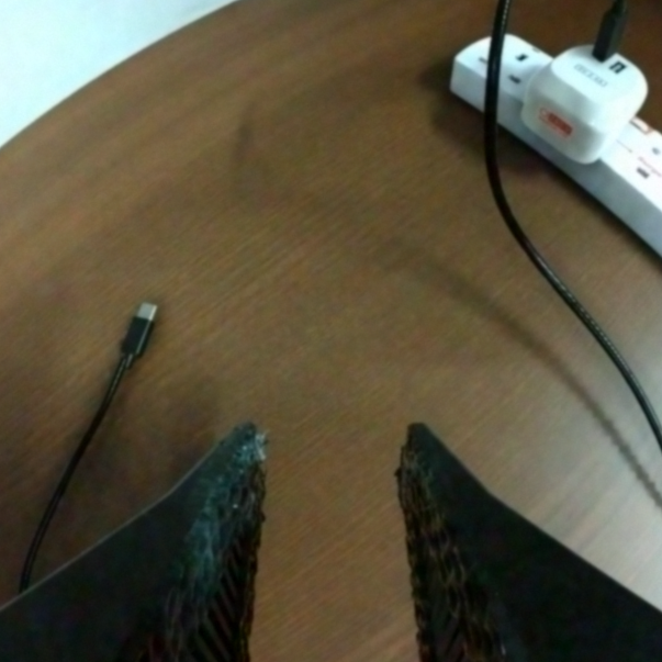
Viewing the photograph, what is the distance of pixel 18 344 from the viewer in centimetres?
21.4

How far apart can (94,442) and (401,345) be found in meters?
0.141

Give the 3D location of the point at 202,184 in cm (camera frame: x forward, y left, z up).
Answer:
(24.1, 6.9, 7.7)

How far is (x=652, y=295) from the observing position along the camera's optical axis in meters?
0.195

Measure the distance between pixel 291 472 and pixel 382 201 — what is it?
0.435 feet

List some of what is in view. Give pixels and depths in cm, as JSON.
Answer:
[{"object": "black usb charging cable", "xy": [552, 278], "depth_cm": 16.6}, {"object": "white charger plug adapter", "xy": [585, 128], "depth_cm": 17.8}]

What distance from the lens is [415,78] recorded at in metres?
0.262

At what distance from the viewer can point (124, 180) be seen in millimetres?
249

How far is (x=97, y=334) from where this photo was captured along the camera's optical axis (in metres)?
0.212

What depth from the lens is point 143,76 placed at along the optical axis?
28.9 centimetres

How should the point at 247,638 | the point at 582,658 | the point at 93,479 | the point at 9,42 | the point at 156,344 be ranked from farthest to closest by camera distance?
1. the point at 9,42
2. the point at 156,344
3. the point at 93,479
4. the point at 247,638
5. the point at 582,658

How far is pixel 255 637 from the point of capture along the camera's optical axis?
0.157m

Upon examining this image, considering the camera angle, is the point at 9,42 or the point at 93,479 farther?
the point at 9,42

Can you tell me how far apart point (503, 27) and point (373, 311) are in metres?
0.125

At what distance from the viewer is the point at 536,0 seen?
298mm

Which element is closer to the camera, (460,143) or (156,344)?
(156,344)

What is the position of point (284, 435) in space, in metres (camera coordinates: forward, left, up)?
(0.187, 0.018, -0.041)

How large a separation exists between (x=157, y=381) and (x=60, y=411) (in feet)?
0.173
